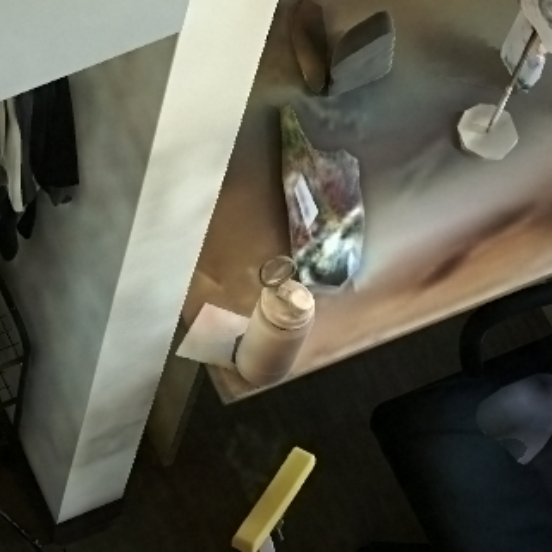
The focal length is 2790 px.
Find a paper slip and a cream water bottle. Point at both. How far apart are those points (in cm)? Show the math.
Paper slip: pixel (212, 348), depth ≈ 444.2 cm
Cream water bottle: pixel (274, 337), depth ≈ 424.5 cm
Offset across the image ≈ 9.0 cm
Depth offset = 444.2 − 424.5 = 19.7 cm
Total distance = √(offset across the image² + depth offset²) = √(9.0² + 19.7²) = 21.7 cm
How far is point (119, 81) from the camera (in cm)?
356.4
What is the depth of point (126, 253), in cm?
384.9
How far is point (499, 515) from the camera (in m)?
4.66
